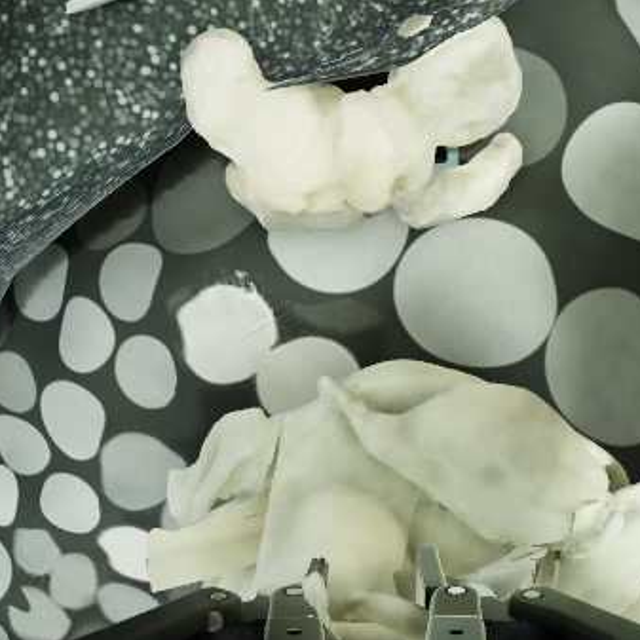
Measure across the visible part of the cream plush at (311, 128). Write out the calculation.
Actual span: about 14.1 cm
Edge pixels: (199, 134), (506, 120)
Apparent span = sqrt((506 - 199)^2 + (134 - 120)^2) = 307 px
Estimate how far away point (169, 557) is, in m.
0.170
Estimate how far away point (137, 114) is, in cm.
23.7
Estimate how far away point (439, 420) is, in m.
0.170
